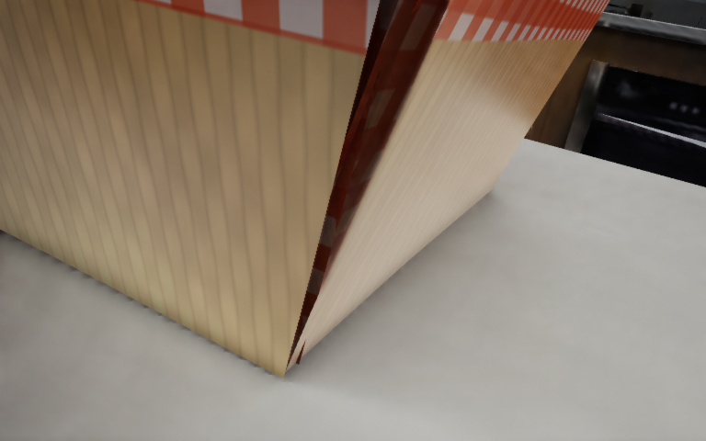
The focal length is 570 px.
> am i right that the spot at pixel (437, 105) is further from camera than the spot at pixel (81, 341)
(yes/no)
no
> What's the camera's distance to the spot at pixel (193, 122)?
75mm
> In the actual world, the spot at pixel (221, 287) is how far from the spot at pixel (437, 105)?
44mm
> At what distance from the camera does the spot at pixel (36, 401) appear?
81mm
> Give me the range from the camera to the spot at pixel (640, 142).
1746mm
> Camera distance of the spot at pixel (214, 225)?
83mm
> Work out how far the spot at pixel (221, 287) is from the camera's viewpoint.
90mm
